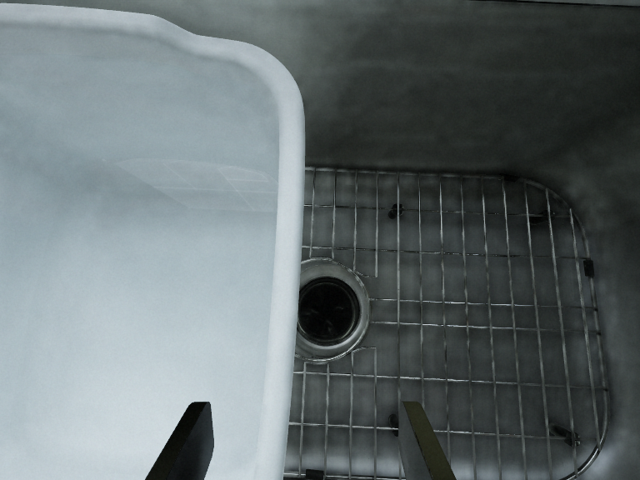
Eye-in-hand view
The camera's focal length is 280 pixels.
1. 20 cm: is the point at x=367, y=390 farther than that from the camera? Return a boolean.
true
2. Tell me the distance from the viewpoint to the sink bottom grid at x=547, y=214. Measure in centimeters.
35.3 cm
3. Tell which is farther away: the point at x=418, y=210 or the point at x=199, y=30.
the point at x=418, y=210
4. The point at x=180, y=85 is how far from the camera? Measure in centimeters.
21.1 cm
5. Distance, the sink bottom grid at x=547, y=214 to the point at x=234, y=49? Measure in centimeters.
39.3 cm
6. How far do you reckon the point at x=180, y=85 is from the point at x=24, y=67? Measure in centimeters.
11.0 cm
